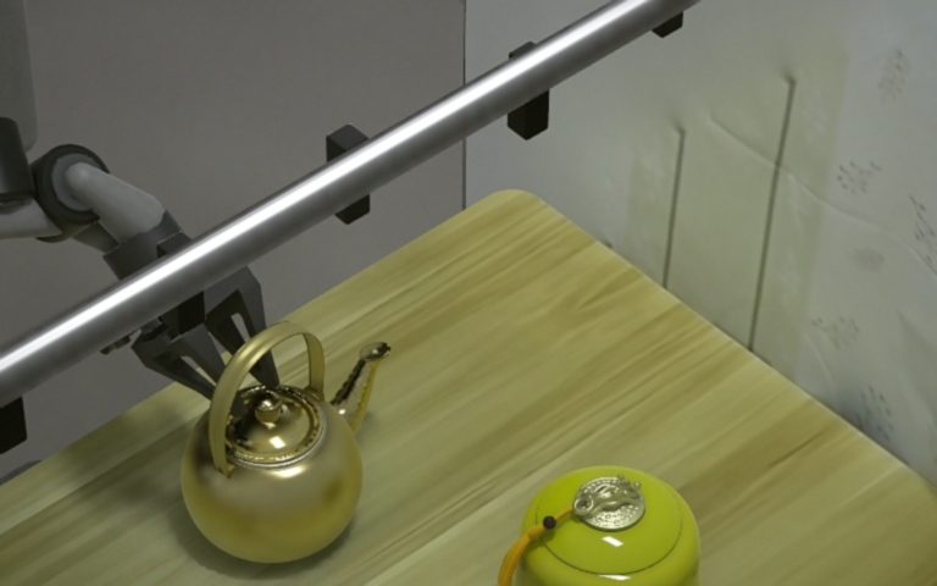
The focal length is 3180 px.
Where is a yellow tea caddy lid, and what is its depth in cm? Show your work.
Location: (622, 525)
Endpoints: (530, 528), (680, 514)
Apparent span = sqrt((680 - 530)**2 + (528 - 514)**2) = 151 px
True span ~ 10.6 cm
Depth = focal length * true span / apparent span = 3180 * 10.6 / 151 = 223.2 cm
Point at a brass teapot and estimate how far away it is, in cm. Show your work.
Location: (281, 503)
Endpoints: (195, 425), (360, 461)
Apparent span = sqrt((360 - 195)**2 + (461 - 425)**2) = 169 px
True span ~ 12.0 cm
Depth = focal length * true span / apparent span = 3180 * 12.0 / 169 = 225.8 cm
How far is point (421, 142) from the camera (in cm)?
133.3
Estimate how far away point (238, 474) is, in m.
2.216
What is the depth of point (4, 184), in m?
2.132
